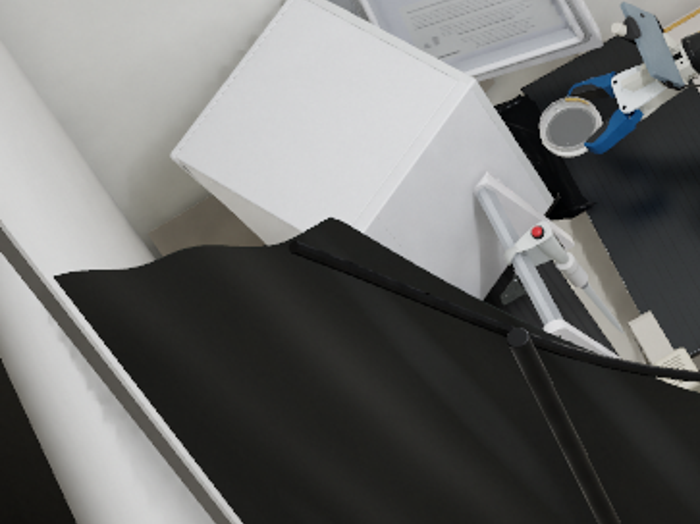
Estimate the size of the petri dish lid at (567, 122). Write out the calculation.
True span: about 9.2 cm
Endpoints: (550, 148), (584, 100)
Span in pixels = sqrt((584 - 550)^2 + (148 - 100)^2) = 59 px
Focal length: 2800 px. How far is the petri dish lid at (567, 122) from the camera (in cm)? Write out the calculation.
Depth = focal length * true span / span in pixels = 2800 * 9.2 / 59 = 436.6 cm
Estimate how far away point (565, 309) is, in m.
4.11
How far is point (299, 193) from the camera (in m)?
3.82
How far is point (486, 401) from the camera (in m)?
2.87
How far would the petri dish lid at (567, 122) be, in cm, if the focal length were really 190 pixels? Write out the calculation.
Depth = focal length * true span / span in pixels = 190 * 9.2 / 59 = 29.6 cm
